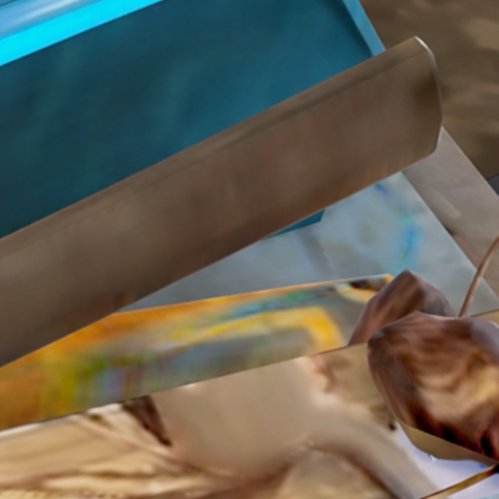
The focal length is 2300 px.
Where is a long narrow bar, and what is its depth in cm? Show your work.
Position in the image: (363, 133)
Edge pixels: (133, 175), (183, 278)
Span in pixels = √((183 − 133)² + (278 − 175)²) = 114 px
Actual span ≈ 2.4 cm
Depth = focal length × actual span / span in pixels = 2300 × 2.4 / 114 = 48.4 cm
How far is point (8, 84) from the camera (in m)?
0.51
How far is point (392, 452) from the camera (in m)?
0.43
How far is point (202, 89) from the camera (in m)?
0.55
